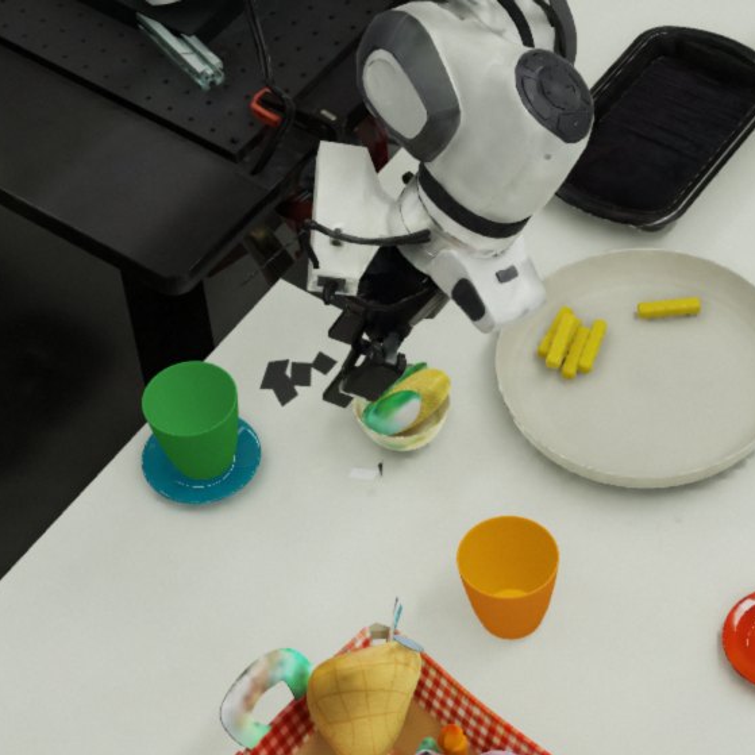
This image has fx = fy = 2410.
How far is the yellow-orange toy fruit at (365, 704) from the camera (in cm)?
167.7
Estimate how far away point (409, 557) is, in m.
1.936
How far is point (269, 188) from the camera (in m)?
2.156
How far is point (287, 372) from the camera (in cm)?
206.6
